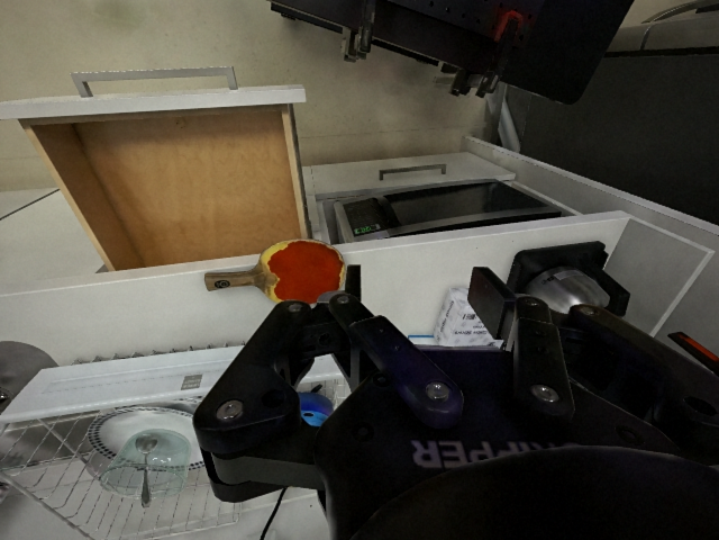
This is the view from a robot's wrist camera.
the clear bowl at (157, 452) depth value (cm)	57.9
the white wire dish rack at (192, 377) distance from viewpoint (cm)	54.2
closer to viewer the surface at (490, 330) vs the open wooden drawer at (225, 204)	surface at (490, 330)
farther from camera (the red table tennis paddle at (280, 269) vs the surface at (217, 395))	red table tennis paddle at (280, 269)
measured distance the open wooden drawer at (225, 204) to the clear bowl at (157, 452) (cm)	51.0
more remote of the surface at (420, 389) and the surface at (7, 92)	surface at (7, 92)
